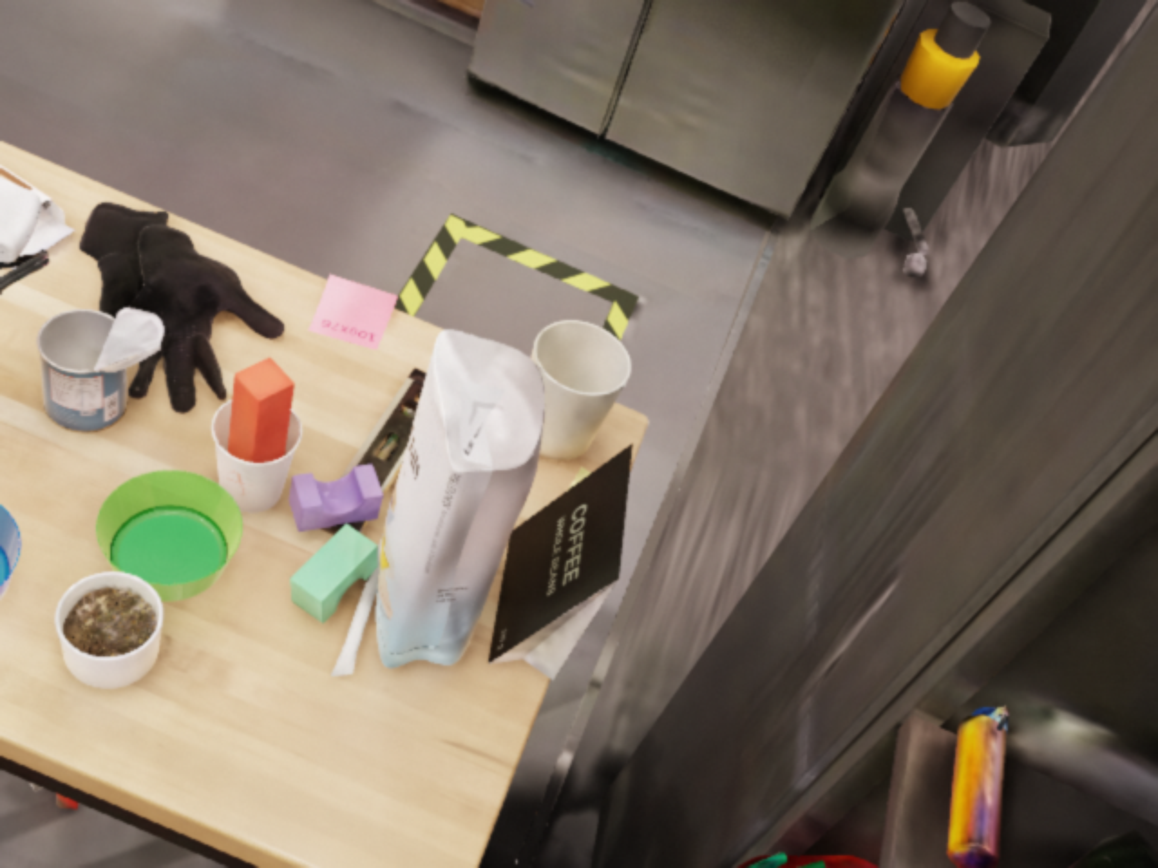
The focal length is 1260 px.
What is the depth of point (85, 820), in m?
1.940
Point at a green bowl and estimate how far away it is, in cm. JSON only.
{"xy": [154, 514], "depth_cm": 113.3}
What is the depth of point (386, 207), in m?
3.005
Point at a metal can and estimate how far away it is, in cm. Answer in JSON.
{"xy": [87, 355], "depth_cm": 119.4}
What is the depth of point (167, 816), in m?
0.986
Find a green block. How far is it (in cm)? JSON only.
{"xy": [322, 583], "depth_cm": 108.9}
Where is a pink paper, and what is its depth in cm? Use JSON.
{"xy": [350, 304], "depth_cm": 135.5}
